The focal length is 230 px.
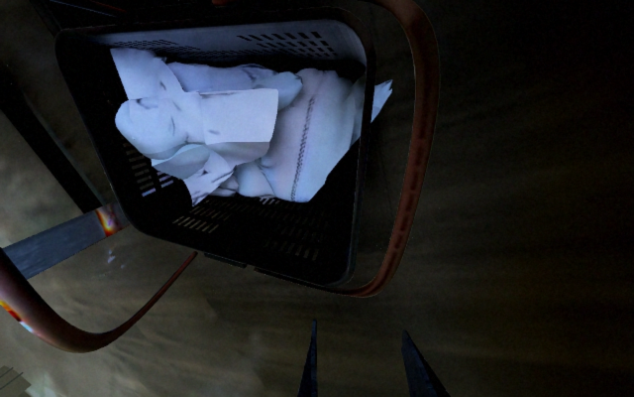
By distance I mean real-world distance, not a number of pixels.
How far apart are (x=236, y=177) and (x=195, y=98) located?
138 mm

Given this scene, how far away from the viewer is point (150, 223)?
0.364 m

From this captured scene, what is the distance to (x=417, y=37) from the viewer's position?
0.461 feet

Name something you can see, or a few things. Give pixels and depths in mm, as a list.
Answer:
- dark basket (170, 26): 194 mm
- crumpled white towel (216, 122): 284 mm

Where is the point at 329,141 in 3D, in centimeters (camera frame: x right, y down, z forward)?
(1.7, -7.8, 32.1)

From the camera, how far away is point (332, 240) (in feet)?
1.068

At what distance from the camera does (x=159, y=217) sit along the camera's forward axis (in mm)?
376

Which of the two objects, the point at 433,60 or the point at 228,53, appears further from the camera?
the point at 228,53

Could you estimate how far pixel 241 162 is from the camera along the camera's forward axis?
0.329m

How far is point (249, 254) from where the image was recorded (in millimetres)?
307

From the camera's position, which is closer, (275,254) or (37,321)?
(37,321)

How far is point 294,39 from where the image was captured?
21.3cm

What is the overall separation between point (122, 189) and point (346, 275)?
33.6cm

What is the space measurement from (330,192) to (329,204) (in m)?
0.024

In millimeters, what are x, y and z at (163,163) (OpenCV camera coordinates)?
(-210, -48, 323)

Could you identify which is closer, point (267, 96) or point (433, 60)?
point (433, 60)

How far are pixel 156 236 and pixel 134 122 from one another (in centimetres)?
16.0

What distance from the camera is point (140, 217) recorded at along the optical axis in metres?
0.361
